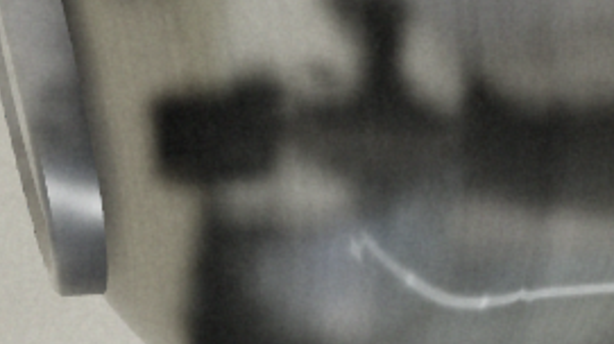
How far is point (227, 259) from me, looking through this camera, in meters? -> 0.097 meters
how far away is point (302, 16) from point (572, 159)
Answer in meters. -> 0.033 meters
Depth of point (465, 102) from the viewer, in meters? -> 0.084 meters
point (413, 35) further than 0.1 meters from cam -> No
